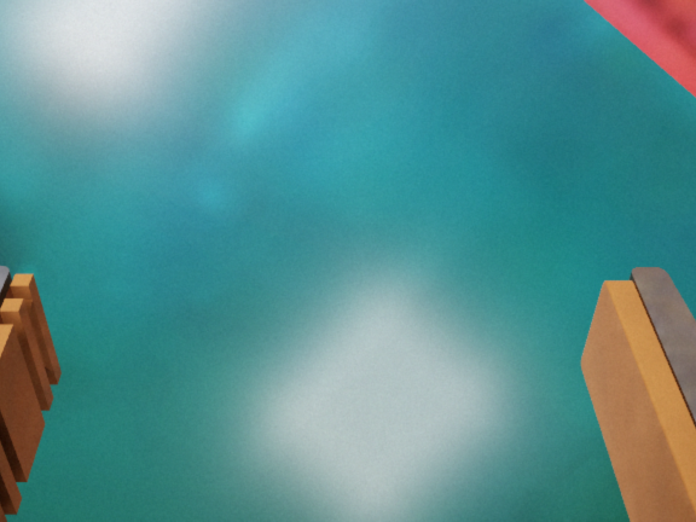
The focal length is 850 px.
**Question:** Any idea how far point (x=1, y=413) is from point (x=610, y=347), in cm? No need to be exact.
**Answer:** approximately 6 cm

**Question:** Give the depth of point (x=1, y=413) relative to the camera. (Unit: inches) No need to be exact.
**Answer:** approximately 3 in

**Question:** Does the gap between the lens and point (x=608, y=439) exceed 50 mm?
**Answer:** yes

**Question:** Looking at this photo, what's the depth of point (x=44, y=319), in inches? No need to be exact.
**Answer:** approximately 4 in

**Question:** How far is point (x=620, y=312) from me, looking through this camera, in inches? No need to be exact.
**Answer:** approximately 4 in

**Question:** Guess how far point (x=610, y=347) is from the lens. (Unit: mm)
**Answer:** approximately 94 mm

